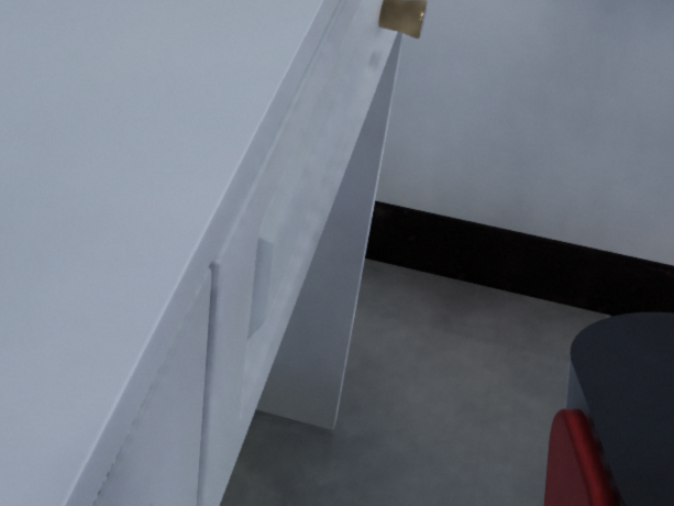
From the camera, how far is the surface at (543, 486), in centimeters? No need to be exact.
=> 122
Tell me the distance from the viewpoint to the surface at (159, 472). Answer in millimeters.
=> 307
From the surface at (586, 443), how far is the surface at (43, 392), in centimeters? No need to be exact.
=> 14
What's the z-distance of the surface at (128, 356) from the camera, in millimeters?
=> 251
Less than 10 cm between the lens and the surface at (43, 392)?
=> no
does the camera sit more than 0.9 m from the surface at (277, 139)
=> no
